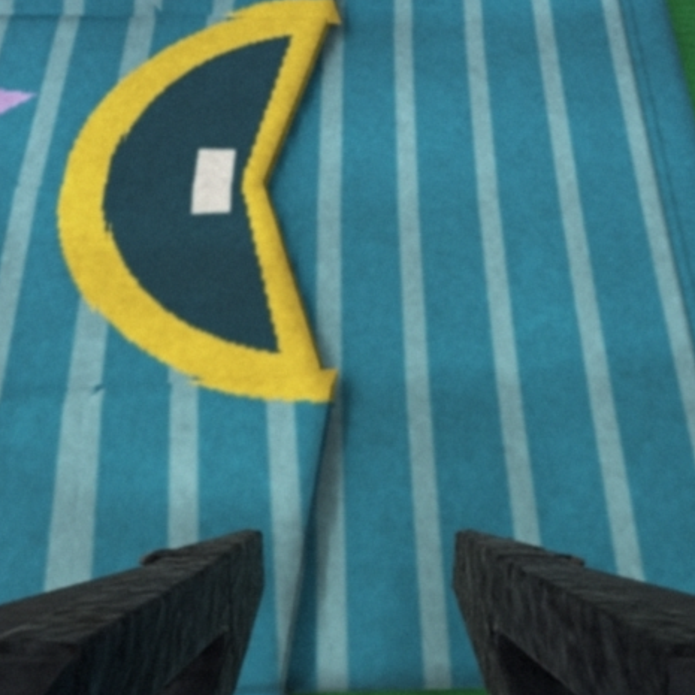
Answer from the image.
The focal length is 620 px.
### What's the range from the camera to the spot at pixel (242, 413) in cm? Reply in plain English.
Looks like 16.9 centimeters.

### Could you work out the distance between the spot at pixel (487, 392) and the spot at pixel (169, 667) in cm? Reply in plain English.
About 12.4 centimeters apart.

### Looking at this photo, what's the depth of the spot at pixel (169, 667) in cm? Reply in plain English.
About 7.3 centimeters from the camera.

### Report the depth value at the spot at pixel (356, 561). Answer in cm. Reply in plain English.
It's roughly 16.1 centimeters from the lens.

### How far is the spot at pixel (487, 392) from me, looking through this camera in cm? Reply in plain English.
The spot at pixel (487, 392) sits about 17.9 centimeters away.

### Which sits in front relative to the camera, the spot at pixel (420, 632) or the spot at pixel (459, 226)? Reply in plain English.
The spot at pixel (420, 632) is nearer.

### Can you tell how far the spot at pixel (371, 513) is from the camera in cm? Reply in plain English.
It's about 16.6 centimeters away.

